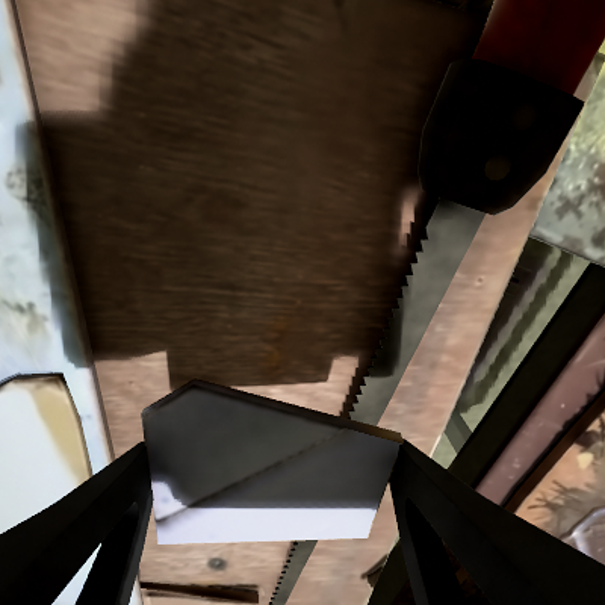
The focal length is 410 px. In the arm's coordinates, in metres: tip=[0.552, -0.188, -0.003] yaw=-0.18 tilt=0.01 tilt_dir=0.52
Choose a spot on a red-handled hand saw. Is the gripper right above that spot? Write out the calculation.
Red-handled hand saw: pixel (495, 109)
Spot straight below the gripper: (273, 368)
Error right in the image ≈ 0.056 m
Error up in the image ≈ 0.087 m
Image right, in the arm's axes = (cos(yaw), sin(yaw)) = (cos(-0.18), sin(-0.18)) = (0.984, -0.179)
Image up, in the arm's axes = (-sin(yaw), cos(yaw)) = (0.179, 0.984)
Move = error right × image right + error up × image up = 0.056 × (0.984, -0.179) + 0.087 × (0.179, 0.984) = (0.071, 0.076) m
Goal = tip + move = (0.552, -0.188) + (0.071, 0.076) = (0.623, -0.112) m
Length of the move = √(0.071² + 0.076²) = 0.104 m
Lined up (within 0.02 m)? 0.104 ≥ 0.02, so no
